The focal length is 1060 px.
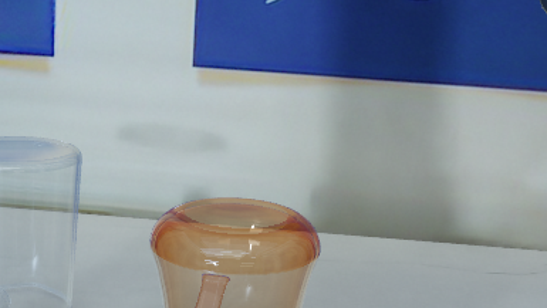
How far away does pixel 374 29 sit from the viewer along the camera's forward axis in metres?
0.893

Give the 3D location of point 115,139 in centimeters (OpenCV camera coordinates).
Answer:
(-14.0, -1.3, 93.7)

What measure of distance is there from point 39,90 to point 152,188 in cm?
13.4

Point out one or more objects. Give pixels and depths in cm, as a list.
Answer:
- clear carafe (7, 237): 65.7 cm

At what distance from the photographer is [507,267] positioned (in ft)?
2.808

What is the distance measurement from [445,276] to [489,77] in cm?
17.8

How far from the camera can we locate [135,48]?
0.917 m

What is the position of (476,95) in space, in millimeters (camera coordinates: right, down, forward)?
(170, -49, 897)

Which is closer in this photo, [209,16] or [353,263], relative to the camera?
[353,263]

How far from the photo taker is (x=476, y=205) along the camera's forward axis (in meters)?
0.918

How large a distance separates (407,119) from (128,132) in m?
0.244

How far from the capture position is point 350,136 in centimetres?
91.5

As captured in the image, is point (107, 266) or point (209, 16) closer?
point (107, 266)

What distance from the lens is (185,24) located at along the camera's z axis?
90.8 centimetres

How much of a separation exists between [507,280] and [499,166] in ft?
0.393

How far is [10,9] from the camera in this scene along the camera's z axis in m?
0.920

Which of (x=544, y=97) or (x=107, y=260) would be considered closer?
(x=107, y=260)

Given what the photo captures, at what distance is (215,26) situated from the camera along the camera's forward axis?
0.905 metres
